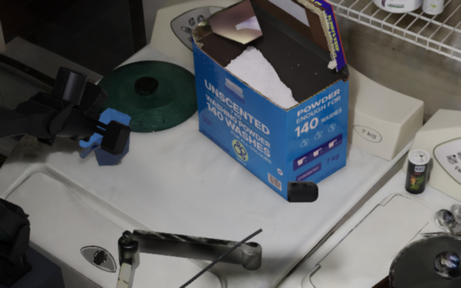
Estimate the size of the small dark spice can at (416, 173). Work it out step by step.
Real size ≈ 9.5 cm
Opposite edges: (414, 194), (420, 149)
Size in pixels = √((420 − 414)² + (194 − 149)²) = 45 px
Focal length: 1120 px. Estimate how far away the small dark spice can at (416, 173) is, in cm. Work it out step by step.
Distance = focal length × real size / size in pixels = 1120 × 9.5 / 45 = 236.4 cm
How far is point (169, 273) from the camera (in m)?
2.158
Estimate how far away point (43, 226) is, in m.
2.296
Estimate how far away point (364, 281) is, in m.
2.051
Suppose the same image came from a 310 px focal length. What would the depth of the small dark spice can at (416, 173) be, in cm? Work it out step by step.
Distance = focal length × real size / size in pixels = 310 × 9.5 / 45 = 65.4 cm
